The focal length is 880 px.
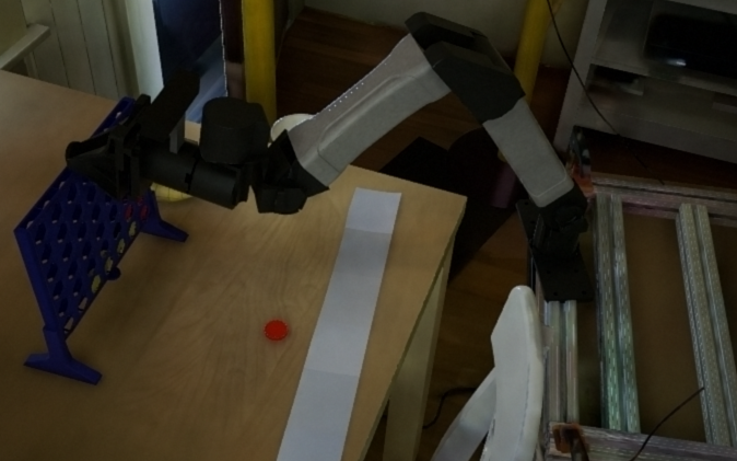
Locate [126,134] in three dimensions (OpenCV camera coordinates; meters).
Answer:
(-0.257, -0.102, 0.937)

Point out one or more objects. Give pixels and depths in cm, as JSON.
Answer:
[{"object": "blue gameboard", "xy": [61, 269], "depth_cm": 104.3}, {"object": "white chair", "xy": [518, 345], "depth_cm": 99.6}]

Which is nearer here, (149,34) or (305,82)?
(149,34)

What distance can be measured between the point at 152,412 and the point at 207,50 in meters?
2.033

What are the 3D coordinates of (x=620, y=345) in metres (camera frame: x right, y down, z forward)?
(0.334, 0.152, 1.164)

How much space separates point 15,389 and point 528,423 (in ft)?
2.077

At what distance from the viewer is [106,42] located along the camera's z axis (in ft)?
6.657

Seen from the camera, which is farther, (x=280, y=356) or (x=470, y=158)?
(x=470, y=158)

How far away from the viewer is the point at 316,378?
1129 millimetres

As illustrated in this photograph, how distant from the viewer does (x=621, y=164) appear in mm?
2628

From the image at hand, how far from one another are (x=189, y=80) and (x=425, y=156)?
1.705 m

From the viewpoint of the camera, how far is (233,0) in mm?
2092

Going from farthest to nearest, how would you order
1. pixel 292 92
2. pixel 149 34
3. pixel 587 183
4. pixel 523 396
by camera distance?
pixel 292 92 > pixel 149 34 > pixel 587 183 > pixel 523 396

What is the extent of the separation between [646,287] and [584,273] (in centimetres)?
11.2

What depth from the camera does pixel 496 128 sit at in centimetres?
102.6

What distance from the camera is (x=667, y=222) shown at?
4.508ft

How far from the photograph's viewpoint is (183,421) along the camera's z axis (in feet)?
3.530

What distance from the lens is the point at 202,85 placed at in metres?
2.784
